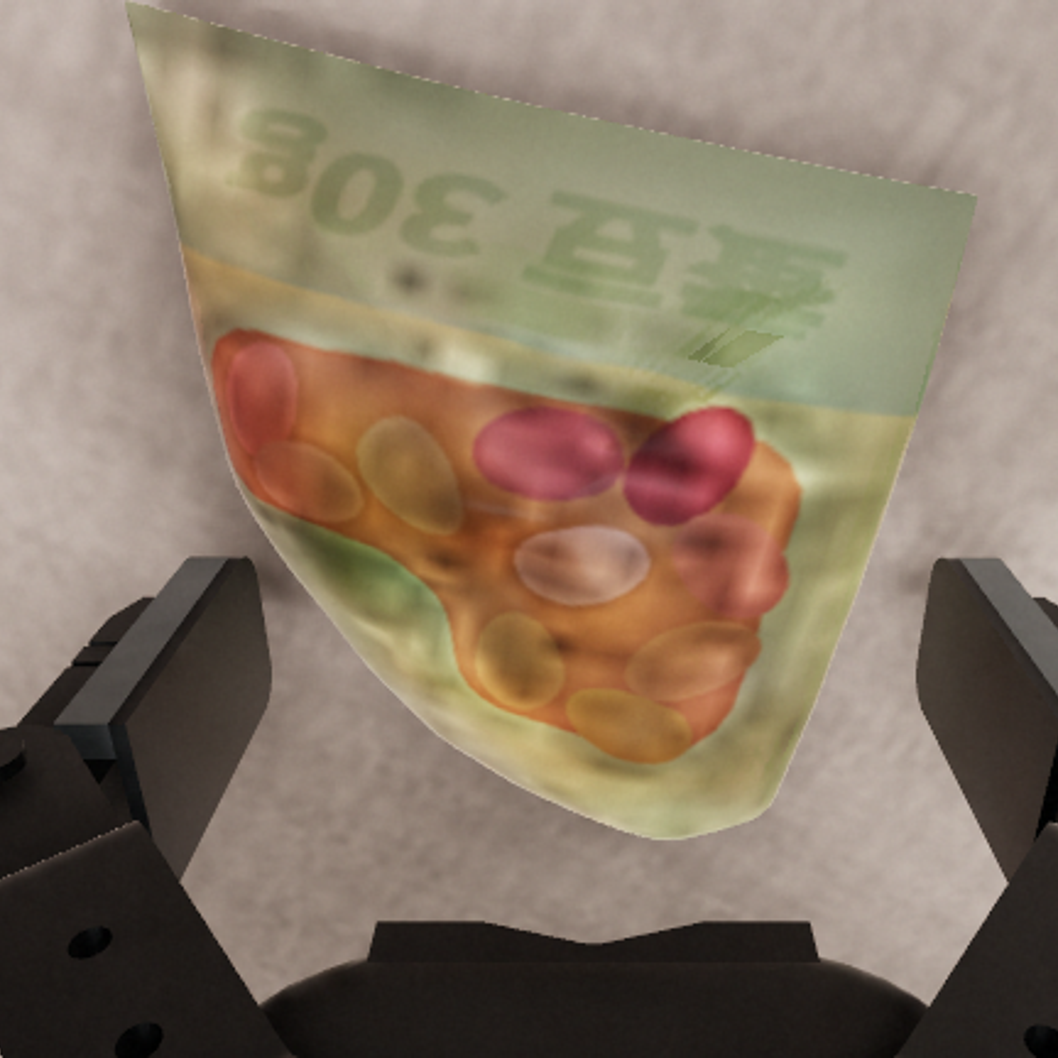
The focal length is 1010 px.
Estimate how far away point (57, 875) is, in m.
0.067
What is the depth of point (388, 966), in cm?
6.8
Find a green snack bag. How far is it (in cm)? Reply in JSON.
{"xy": [618, 420], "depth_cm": 11.0}
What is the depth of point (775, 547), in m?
0.117
